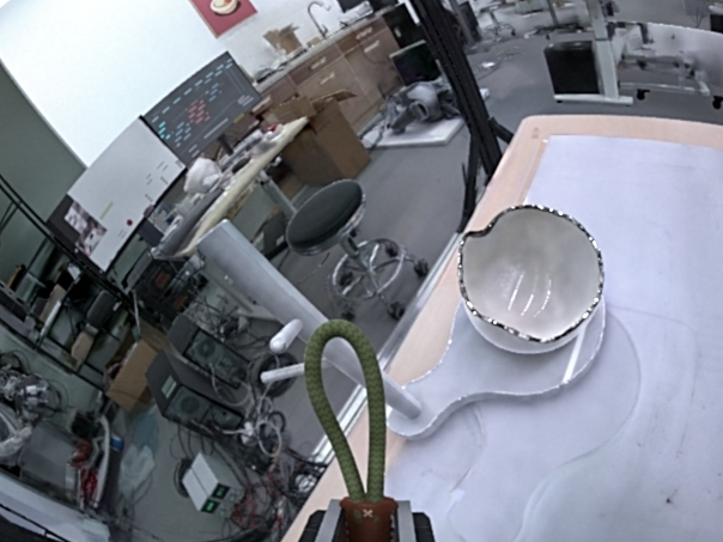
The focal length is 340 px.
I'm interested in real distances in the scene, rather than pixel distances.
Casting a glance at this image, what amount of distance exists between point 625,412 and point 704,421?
0.078 metres

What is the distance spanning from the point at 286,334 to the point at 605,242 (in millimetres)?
358

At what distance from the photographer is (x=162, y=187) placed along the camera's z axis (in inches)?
49.42

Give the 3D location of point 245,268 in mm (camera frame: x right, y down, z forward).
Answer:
(-57, -2, 162)

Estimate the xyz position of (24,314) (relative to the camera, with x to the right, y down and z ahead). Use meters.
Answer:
(-0.186, 0.019, 0.121)

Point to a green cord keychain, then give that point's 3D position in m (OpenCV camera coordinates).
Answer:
(364, 513), at (-0.001, 0.086, 0.100)

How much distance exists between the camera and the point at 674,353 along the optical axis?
20.6cm

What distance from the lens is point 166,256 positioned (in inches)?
47.77

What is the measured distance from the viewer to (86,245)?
102.5cm

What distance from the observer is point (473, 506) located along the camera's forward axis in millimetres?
228

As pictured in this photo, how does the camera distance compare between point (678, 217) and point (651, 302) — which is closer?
point (651, 302)

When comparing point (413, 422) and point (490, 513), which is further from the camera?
point (413, 422)

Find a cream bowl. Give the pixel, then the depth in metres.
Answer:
(527, 265), 0.318 metres

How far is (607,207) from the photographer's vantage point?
1.121ft

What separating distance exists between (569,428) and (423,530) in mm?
211

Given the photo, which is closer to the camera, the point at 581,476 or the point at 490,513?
the point at 581,476

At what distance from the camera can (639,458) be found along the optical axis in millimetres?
175

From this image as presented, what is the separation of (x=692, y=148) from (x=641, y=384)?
1.268 ft

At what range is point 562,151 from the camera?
44.7 centimetres
